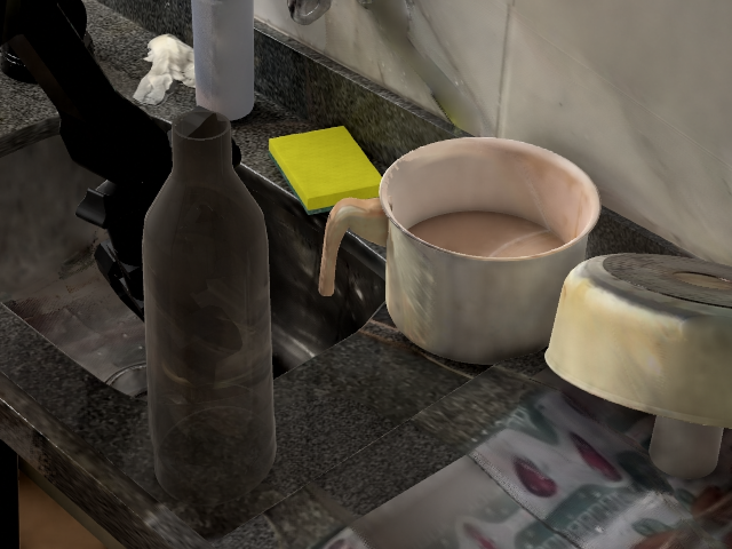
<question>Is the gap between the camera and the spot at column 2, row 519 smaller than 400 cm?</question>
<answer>yes</answer>
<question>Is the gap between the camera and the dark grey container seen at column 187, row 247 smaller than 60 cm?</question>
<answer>no</answer>
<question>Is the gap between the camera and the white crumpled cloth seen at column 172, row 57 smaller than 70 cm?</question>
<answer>no</answer>
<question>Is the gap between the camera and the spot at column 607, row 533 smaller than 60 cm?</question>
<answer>no</answer>
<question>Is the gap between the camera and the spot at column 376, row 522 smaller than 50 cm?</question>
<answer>no</answer>
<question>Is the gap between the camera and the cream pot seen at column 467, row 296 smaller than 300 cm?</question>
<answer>yes</answer>
